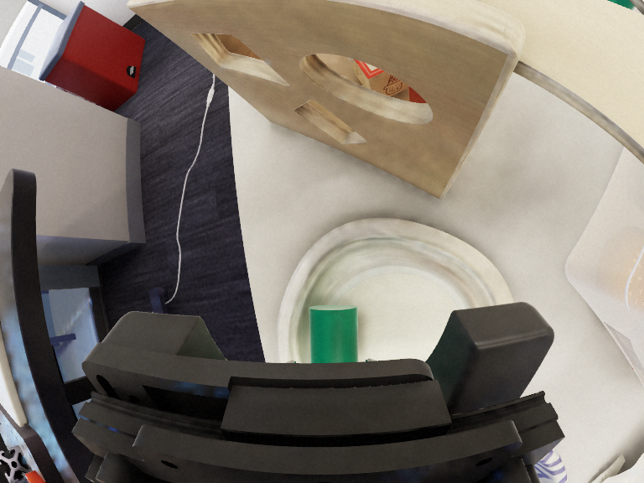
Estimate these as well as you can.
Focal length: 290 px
The estimated depth of the red container at pixel [106, 59] from the camera is one hundred eleven centimetres.
Point [540, 71] is at a depth of four centimetres.
From the viewpoint of this photo, point [180, 90] is one hundred twenty-three centimetres away.
In this image, the depth of point [210, 70] is roughly thirteen centimetres.
From the lens, point [202, 99] is about one hundred eighteen centimetres away.
